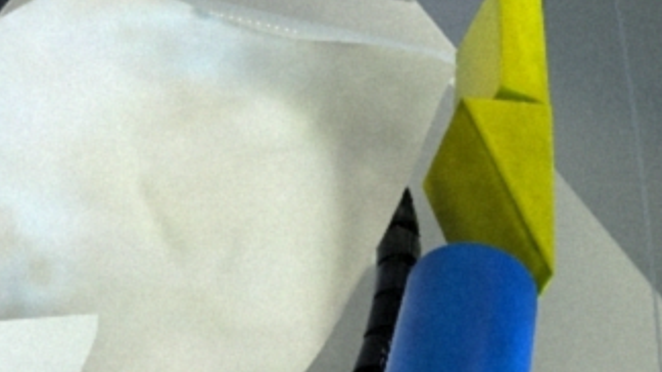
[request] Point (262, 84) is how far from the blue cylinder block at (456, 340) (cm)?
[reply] The distance is about 10.9 cm.
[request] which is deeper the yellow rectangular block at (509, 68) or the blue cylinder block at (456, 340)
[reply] The yellow rectangular block is the more distant one.
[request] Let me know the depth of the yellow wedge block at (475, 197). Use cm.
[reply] Approximately 27.0 cm.
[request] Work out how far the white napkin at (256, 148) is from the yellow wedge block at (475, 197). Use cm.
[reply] Estimated: 5.5 cm.
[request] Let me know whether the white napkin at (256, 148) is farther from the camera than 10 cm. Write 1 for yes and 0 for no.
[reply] 1
